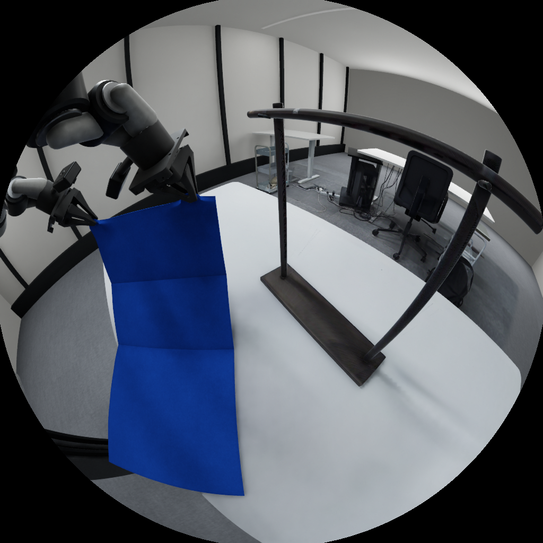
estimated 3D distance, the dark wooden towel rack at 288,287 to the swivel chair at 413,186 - 168 centimeters
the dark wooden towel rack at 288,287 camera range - 45 centimeters
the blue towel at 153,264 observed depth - 34 centimeters
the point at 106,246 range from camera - 30 centimeters
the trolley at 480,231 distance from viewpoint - 87 centimeters
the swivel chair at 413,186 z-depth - 126 centimeters
